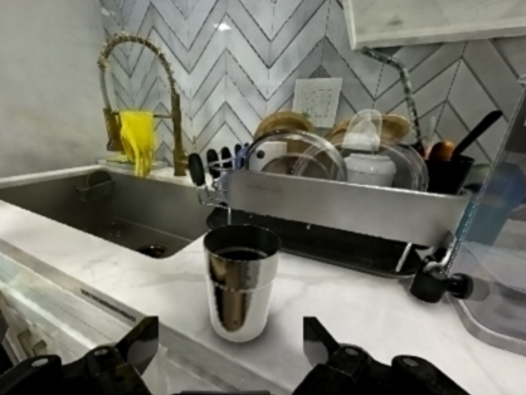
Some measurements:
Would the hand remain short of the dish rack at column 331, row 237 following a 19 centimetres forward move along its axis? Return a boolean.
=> True
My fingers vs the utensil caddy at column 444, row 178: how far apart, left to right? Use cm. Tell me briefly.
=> Approximately 23.2 centimetres right.
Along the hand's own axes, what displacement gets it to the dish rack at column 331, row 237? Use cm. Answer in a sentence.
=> Shift 17.4 centimetres right, 4.6 centimetres up and 26.5 centimetres forward.
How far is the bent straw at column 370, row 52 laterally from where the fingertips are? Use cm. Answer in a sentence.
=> It comes to 17.5 centimetres right.
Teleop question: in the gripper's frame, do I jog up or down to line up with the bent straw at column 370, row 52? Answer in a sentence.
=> In the gripper frame, the vertical direction toward the bent straw at column 370, row 52 is up.
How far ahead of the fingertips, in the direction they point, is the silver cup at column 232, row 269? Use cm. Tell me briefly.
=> Roughly 2.7 centimetres.
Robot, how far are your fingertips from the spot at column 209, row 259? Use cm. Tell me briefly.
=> Estimated at 5.5 centimetres.
